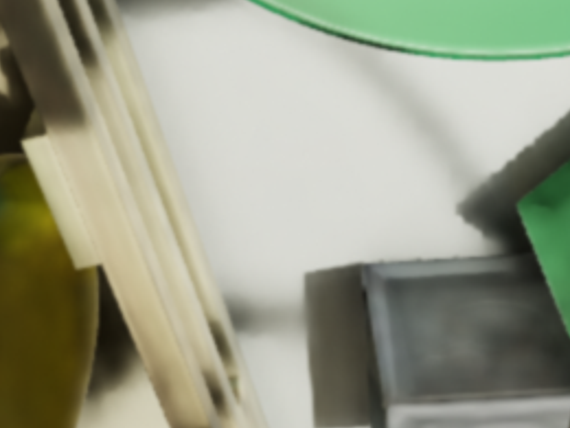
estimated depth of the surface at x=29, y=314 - 22.7 cm
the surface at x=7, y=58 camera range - 23.6 cm
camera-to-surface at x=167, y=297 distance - 22.1 cm
